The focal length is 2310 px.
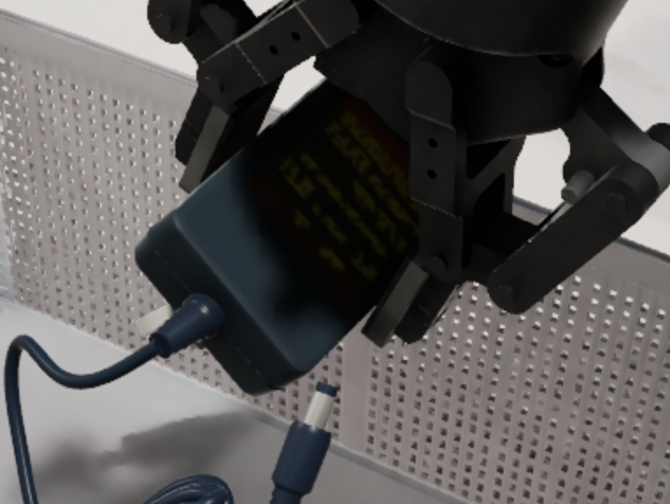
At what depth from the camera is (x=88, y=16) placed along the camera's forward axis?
3.359ft

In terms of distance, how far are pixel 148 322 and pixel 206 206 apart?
17.1cm

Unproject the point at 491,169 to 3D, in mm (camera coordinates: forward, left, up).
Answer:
(544, -37, 19)

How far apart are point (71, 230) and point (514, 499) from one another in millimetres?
188

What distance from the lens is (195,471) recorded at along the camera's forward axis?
0.80 metres

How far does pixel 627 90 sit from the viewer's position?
3.192 feet

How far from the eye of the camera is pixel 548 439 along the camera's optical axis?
2.462 feet

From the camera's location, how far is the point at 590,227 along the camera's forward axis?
51.8 centimetres

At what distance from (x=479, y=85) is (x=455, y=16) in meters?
0.04

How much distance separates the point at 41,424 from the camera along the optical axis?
2.690ft

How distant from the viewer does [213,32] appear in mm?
561

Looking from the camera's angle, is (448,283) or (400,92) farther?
(448,283)

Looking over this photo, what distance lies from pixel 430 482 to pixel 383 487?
1.6 centimetres

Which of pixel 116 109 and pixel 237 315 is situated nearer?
pixel 237 315

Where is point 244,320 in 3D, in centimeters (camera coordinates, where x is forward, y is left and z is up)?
(55.7, 2.2, -1.6)

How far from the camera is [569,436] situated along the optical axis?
744mm

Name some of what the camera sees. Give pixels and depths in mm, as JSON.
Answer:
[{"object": "black power cord", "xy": [256, 225], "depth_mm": 566}]
